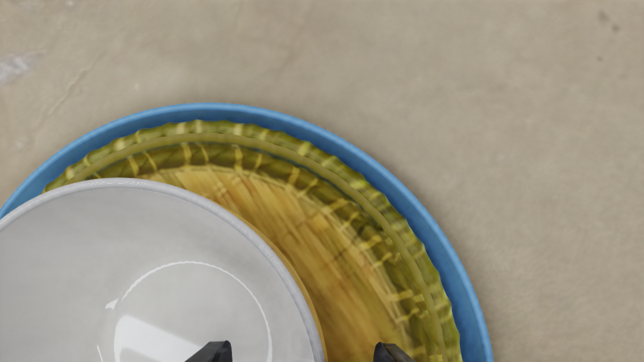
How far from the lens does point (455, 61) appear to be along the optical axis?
0.212 metres

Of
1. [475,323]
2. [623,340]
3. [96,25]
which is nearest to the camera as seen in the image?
[475,323]

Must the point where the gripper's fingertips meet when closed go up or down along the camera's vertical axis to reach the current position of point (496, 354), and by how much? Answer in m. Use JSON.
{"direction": "down", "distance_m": 0.024}

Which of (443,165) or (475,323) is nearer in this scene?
(475,323)

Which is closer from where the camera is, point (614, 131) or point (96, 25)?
point (614, 131)

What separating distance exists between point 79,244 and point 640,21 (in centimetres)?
21.2

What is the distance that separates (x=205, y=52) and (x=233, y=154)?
5.5 centimetres

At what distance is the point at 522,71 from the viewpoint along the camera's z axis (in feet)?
0.682

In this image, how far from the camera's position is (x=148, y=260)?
0.657ft

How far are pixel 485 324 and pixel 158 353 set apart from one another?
0.114 m

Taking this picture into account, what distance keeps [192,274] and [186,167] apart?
1.53 inches

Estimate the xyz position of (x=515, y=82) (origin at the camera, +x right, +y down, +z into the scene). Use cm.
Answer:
(7.3, -3.7, 20.8)

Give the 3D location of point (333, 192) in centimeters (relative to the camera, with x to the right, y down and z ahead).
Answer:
(0.4, 0.4, 19.1)

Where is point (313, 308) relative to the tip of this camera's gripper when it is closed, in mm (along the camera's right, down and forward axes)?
(3, -5, 7)

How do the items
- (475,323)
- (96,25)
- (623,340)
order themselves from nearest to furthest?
(475,323) → (623,340) → (96,25)

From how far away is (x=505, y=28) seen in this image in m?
0.210

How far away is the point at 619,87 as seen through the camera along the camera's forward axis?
202 mm

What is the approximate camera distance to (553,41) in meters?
0.207

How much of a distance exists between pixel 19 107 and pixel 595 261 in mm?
241

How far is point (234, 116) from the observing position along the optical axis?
0.196 metres

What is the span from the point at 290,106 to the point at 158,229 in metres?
0.070

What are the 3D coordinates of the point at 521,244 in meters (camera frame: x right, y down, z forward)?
(0.074, 0.023, 0.205)

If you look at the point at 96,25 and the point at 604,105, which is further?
the point at 96,25

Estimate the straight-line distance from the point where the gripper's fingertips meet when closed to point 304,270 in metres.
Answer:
0.058

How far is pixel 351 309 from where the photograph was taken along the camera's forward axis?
0.639ft

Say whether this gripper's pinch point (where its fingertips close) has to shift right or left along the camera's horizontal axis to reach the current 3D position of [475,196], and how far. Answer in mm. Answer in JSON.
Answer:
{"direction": "right", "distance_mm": 63}

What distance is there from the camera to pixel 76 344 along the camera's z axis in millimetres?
198
